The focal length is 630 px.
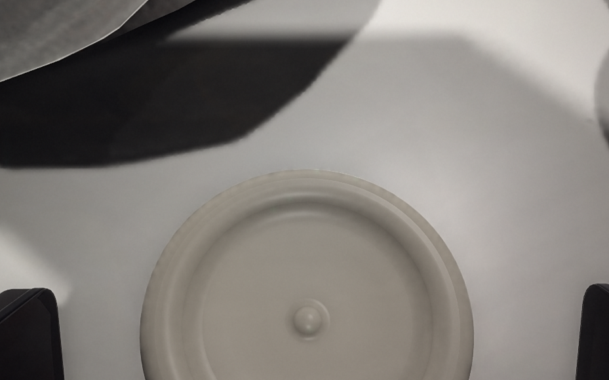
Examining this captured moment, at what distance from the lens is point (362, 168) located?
140mm

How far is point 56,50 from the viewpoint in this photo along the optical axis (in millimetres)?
127

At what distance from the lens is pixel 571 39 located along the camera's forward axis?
0.16m

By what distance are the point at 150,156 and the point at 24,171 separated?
0.089 ft

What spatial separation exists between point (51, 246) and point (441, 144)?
0.287 feet

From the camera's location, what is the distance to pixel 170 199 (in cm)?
13.6

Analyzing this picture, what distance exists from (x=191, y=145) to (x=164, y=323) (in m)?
0.08

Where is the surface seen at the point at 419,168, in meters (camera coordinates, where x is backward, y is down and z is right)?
(-0.140, -0.005, 0.026)

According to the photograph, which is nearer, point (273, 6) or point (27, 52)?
point (27, 52)

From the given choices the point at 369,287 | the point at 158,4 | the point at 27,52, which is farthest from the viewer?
the point at 158,4

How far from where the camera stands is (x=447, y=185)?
13.9 cm

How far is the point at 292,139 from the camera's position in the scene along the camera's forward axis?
0.14 m

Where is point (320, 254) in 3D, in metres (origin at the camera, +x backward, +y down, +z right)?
(-0.074, 0.008, 0.002)

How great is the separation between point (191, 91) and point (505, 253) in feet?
0.26

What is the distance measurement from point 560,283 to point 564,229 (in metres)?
0.01

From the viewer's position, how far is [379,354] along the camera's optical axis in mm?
69

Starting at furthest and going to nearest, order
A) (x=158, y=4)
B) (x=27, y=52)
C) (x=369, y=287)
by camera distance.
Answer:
(x=158, y=4)
(x=27, y=52)
(x=369, y=287)

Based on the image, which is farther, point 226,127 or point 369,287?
point 226,127

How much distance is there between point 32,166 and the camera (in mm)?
138

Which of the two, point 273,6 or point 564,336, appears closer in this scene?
point 564,336

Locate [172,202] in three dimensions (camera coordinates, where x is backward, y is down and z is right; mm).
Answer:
(-135, 3, -29)

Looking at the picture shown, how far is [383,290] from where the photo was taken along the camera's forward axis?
72 millimetres

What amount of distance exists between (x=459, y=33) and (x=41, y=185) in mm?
104
